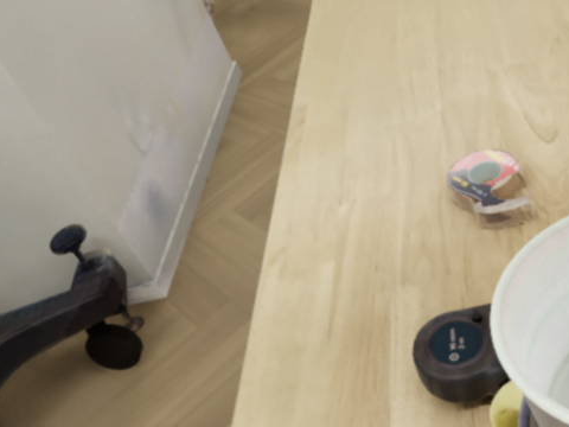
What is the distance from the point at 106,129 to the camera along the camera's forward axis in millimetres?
1792

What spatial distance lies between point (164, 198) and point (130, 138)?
18.1cm

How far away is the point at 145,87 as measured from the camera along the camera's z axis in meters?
2.005

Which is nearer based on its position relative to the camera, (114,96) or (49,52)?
(49,52)

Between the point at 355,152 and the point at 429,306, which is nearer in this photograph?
the point at 429,306

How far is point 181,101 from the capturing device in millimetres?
2184

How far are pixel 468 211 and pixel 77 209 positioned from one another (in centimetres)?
124.0

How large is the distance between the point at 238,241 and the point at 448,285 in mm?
1352

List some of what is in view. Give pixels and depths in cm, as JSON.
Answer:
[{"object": "tape dispenser", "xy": [493, 214], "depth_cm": 60.5}]

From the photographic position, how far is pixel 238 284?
1795 mm

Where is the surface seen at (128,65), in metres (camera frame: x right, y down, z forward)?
(-0.386, -0.366, 1.949)

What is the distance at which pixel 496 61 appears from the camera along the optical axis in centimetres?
80.3

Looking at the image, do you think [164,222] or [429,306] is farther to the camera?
[164,222]

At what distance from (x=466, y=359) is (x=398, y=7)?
0.613 meters

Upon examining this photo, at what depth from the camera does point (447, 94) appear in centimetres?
79.1

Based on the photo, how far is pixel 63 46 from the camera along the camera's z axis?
170.4cm

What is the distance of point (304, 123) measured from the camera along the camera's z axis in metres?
0.857

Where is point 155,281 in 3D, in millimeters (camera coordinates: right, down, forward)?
(-301, 160, 1837)
